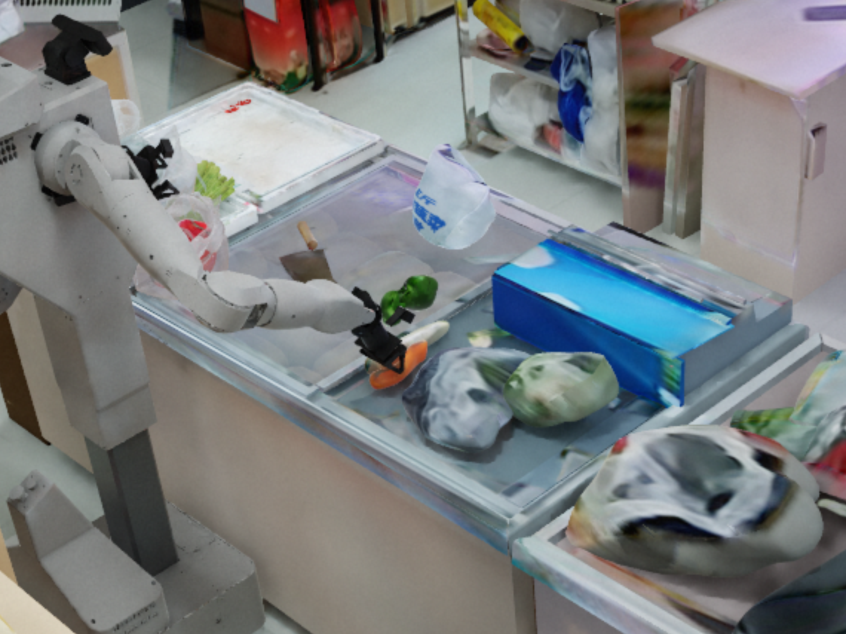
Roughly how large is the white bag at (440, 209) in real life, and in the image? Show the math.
Physical size ≈ 21.7 cm
Edges: (418, 232), (477, 173)
Size in pixels = √((477 − 418)² + (232 − 173)²) = 83 px
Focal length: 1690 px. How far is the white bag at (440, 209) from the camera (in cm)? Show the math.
Distance = focal length × physical size ÷ size in pixels = 1690 × 21.7 ÷ 83 = 441.8 cm
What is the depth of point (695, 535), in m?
3.24
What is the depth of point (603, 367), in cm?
364.7
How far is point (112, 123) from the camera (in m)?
3.67
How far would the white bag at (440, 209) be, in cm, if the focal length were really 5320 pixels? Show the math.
Distance = focal length × physical size ÷ size in pixels = 5320 × 21.7 ÷ 83 = 1390.9 cm
